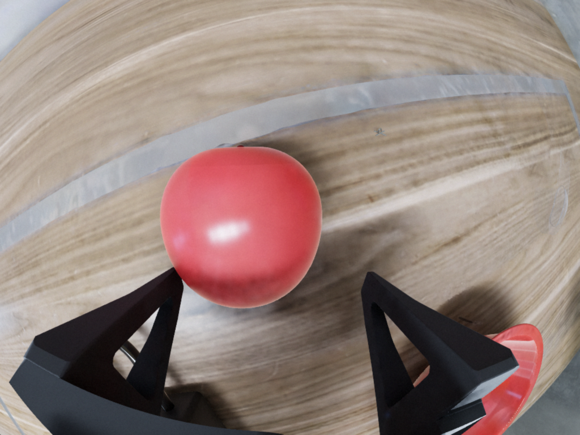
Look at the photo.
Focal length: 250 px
The distance between the lens and the point at (155,397) is 2.9 inches.
The z-distance from the camera to the point at (93,80) is 5.6 inches.
The point at (281,368) appears at a camera distance of 6.0 inches.
The camera depth at the point at (170,244) is 3.5 inches.
The point at (102,103) has a depth from the camera of 5.7 inches.
Going straight from the point at (93,80) to the point at (481,110) covers 13.4 inches.
Seen from the camera, the point at (481,110) lies at a depth of 6.6 inches.
